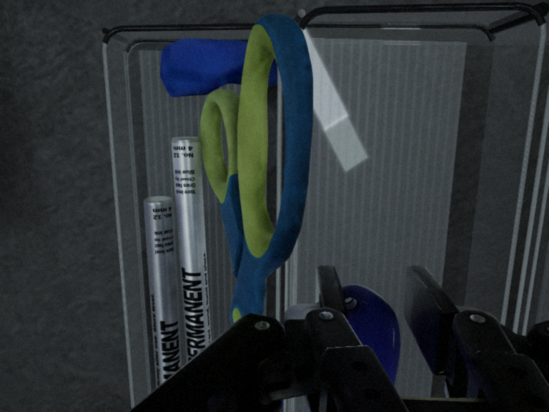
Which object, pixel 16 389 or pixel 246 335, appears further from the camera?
pixel 16 389

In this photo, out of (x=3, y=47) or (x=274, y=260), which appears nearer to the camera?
(x=274, y=260)

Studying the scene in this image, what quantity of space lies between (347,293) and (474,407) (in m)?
0.075

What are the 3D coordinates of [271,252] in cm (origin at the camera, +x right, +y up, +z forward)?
(-0.1, -1.5, 14.3)

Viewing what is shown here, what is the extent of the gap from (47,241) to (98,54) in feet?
0.321

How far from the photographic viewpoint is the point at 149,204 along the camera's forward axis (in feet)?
0.625

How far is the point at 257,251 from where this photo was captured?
150 mm

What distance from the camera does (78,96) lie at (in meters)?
0.204

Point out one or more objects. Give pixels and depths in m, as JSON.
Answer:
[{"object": "marker", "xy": [156, 227], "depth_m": 0.192}]

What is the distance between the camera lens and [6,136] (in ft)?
0.684

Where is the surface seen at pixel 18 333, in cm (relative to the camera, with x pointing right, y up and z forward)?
(-14.0, -7.0, 23.3)

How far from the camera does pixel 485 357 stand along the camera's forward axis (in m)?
0.096

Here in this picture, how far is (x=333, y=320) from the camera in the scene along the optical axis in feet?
0.391

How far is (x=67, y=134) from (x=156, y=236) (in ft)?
0.227

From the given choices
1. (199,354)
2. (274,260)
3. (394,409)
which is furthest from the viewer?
(274,260)

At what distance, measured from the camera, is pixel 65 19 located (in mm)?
195

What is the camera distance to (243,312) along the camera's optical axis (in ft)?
0.564

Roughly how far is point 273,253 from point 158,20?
12.6cm
